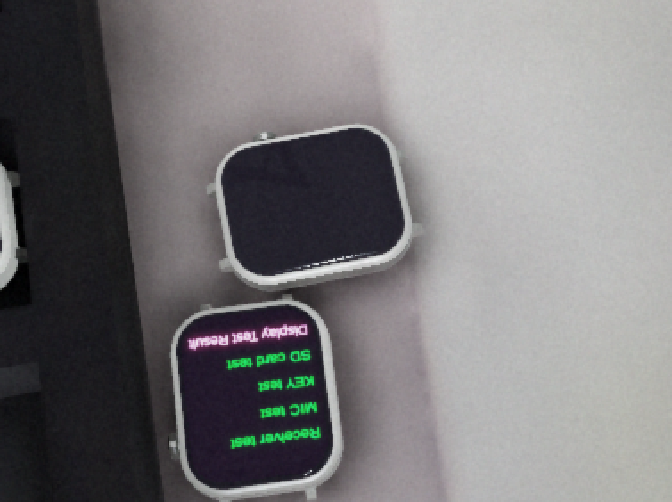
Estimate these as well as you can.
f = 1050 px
Q: Quick one: is the dark-screened watch located at (312, 226) under 3 centimeters wide? Yes or no?
A: no
